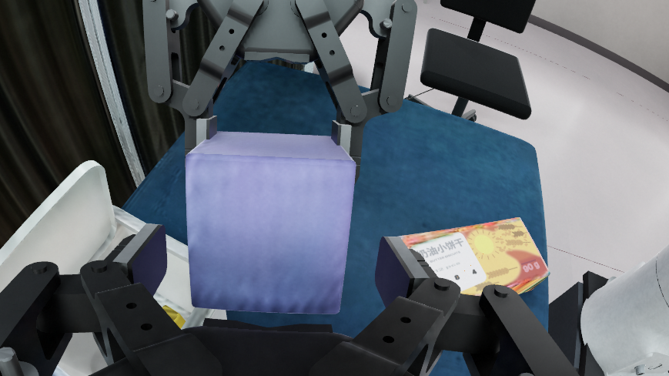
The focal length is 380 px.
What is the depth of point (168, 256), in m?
0.300
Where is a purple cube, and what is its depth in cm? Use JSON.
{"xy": [252, 204], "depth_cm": 15.3}
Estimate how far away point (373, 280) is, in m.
0.441
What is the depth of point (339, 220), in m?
0.155
